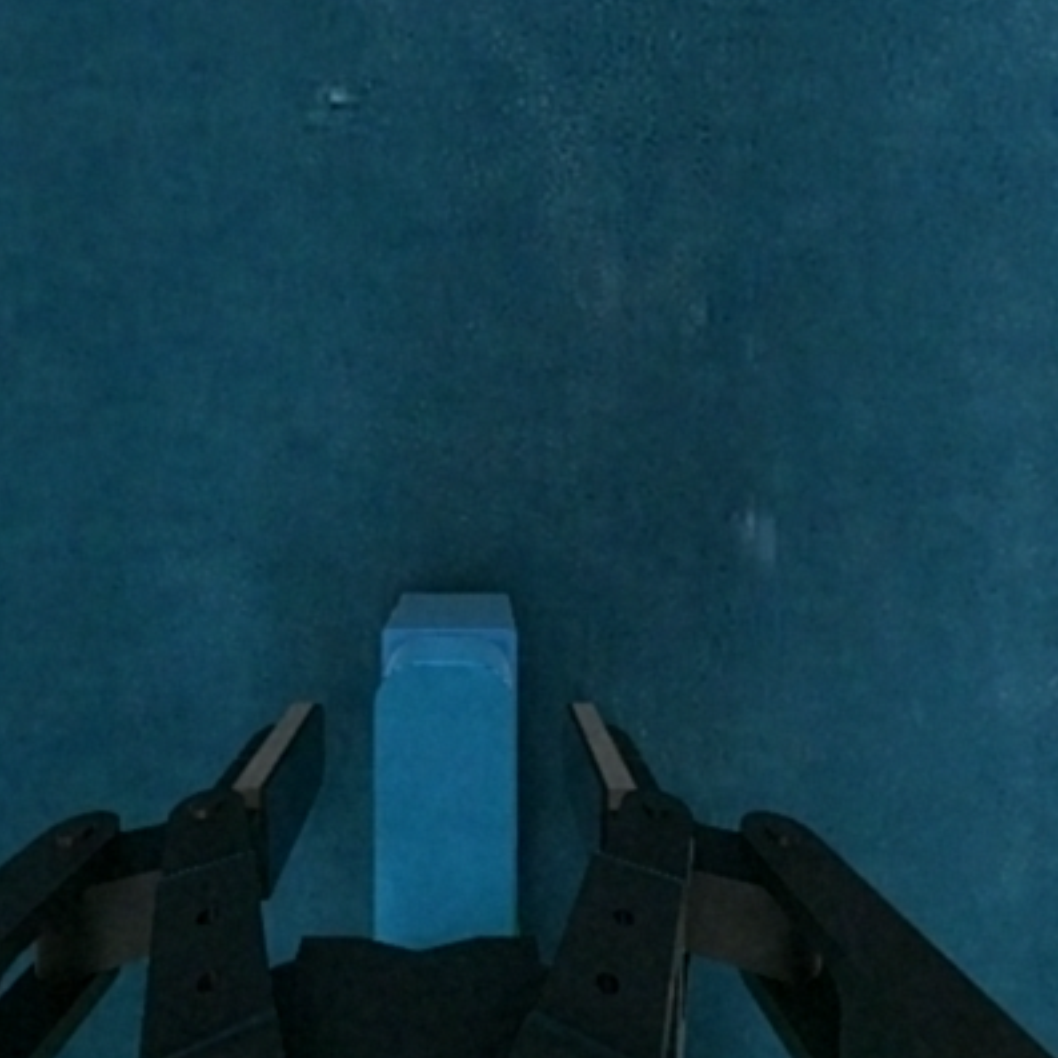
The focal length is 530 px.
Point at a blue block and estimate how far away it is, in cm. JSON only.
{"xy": [443, 640], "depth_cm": 11.7}
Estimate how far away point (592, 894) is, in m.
0.068
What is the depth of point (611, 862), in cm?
7.3
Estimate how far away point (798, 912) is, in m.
0.073
